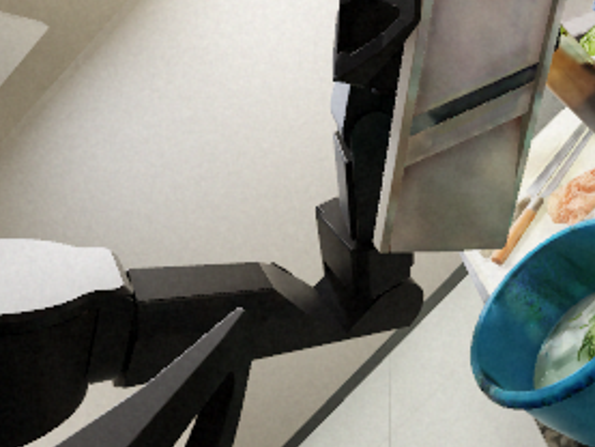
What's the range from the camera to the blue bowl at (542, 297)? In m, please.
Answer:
0.374 m.
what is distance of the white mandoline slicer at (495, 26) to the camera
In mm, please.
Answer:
203 mm.
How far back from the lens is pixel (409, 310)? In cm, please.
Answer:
55.7 cm.
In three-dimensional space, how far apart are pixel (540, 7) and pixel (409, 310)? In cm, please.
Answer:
42.3 cm.
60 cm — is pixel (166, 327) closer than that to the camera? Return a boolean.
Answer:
True
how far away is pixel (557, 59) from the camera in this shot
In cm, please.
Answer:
59.6 cm.
